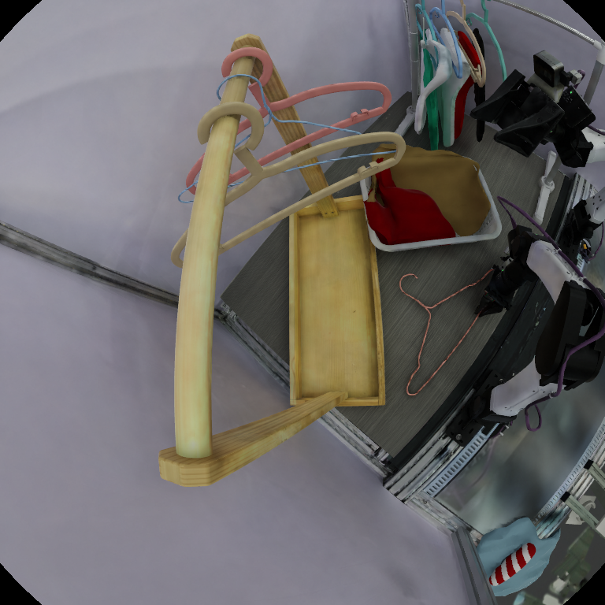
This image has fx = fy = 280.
depth from camera for the teal hanger @ x=503, y=77
In cm, please. Leave out the unit. 33.5
How much further from the lens than the beige hanger @ x=361, y=171 is the wooden clothes rack @ x=336, y=295? In cm, please. Leave out the unit. 37.6
So how far away from us is the white basket @ x=495, y=224 in this picture? In cm, please. Leave out the unit. 55.7
Is the spot at pixel x=367, y=453 nearer the camera than the blue hanger @ x=458, y=51 is? Yes or no? no
Give the 3D distance separating the beige hanger @ x=361, y=171 and the teal hanger @ x=503, y=77. In cm, please. Leave out the unit. 45.3
Tell me the distance from the camera to the thick pink hanger @ x=361, y=86. In cm, please. Leave out the unit. 34.9
Depth-wise, the spot at pixel x=302, y=157 or the spot at pixel x=486, y=278: which comes first? spot at pixel x=302, y=157
